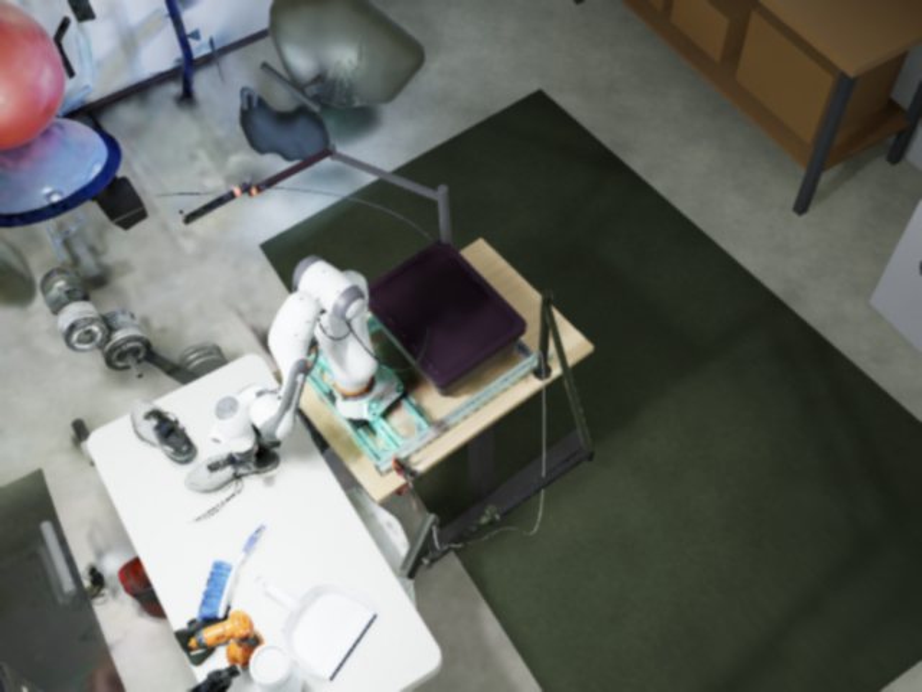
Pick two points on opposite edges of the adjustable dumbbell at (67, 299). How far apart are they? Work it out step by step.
True span ≈ 30.1 cm
Opposite edges: (53, 269), (93, 350)
Apparent span = √((93 - 53)² + (350 - 269)²) = 90 px
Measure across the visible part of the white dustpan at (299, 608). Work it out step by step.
True span ≈ 33.6 cm
Opposite edges: (256, 578), (354, 647)
Apparent span = √((354 - 256)² + (647 - 578)²) = 120 px
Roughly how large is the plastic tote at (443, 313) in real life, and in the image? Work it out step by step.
True span ≈ 47.3 cm
Opposite edges: (400, 263), (490, 367)
Apparent span = √((490 - 400)² + (367 - 263)²) = 138 px
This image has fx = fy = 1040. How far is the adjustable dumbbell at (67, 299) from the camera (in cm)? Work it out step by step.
Distance from the camera = focal length · true span / apparent span = 1040 · 30.1 / 90 = 347.8 cm
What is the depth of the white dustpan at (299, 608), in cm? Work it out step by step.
Distance from the camera = focal length · true span / apparent span = 1040 · 33.6 / 120 = 291.2 cm
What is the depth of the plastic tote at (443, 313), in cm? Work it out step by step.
Distance from the camera = focal length · true span / apparent span = 1040 · 47.3 / 138 = 356.5 cm
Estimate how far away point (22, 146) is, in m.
4.07
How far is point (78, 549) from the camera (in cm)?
400.0
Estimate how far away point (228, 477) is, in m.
3.12
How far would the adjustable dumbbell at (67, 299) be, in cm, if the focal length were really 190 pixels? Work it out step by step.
Distance from the camera = focal length · true span / apparent span = 190 · 30.1 / 90 = 63.5 cm
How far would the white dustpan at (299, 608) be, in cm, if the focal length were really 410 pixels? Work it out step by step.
Distance from the camera = focal length · true span / apparent span = 410 · 33.6 / 120 = 114.8 cm
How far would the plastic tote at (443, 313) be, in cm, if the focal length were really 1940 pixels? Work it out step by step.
Distance from the camera = focal length · true span / apparent span = 1940 · 47.3 / 138 = 664.9 cm
